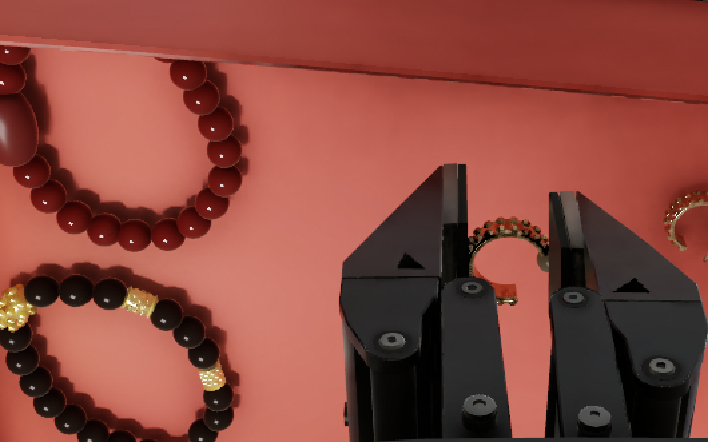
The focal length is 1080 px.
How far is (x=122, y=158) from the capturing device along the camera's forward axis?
265 mm

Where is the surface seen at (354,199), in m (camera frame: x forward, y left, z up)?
(0.270, 0.000, 0.005)

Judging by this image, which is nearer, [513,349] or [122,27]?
[122,27]

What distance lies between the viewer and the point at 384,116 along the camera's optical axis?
0.842ft

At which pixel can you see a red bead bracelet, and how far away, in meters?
(11,110), 0.246 meters

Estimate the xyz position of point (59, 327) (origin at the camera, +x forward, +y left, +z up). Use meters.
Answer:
(0.296, 0.077, -0.028)

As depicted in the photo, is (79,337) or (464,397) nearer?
(464,397)

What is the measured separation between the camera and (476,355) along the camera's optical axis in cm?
13.9

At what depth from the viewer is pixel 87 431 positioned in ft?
1.00

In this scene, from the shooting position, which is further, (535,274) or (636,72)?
(535,274)

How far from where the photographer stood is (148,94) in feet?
0.84

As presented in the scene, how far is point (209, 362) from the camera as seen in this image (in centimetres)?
28.9

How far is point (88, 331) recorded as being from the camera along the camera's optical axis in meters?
0.30

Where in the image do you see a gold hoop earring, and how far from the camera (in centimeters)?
(480, 238), 19.8 centimeters

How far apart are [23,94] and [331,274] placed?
3.41 inches

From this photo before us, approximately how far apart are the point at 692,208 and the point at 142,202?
5.41 inches

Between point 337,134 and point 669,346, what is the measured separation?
0.440ft

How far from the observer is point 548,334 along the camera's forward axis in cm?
29.3

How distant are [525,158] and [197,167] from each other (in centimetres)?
8.0
